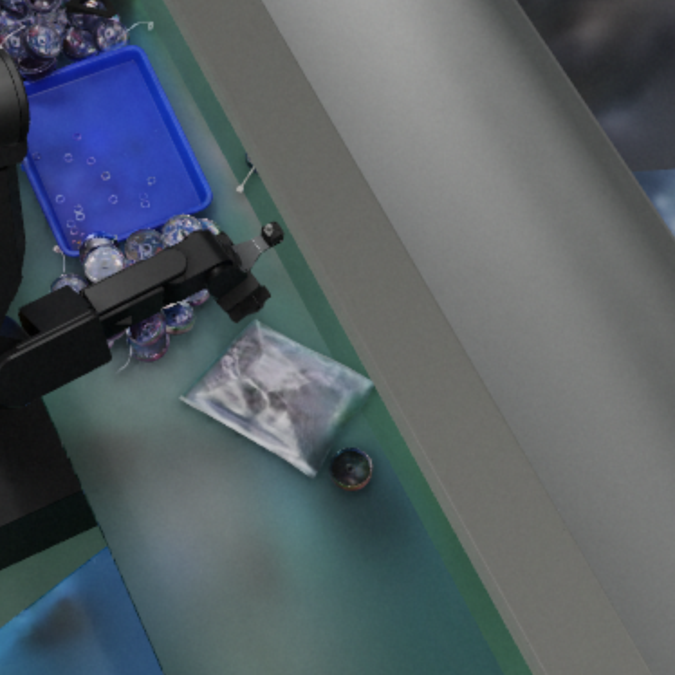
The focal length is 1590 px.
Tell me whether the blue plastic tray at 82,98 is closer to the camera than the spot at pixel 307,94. No.
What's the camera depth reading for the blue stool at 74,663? 2.56 meters.
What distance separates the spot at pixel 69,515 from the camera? 2.95 meters.
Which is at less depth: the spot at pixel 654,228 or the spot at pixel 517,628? The spot at pixel 517,628.
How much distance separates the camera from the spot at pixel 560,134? 1.41 meters.
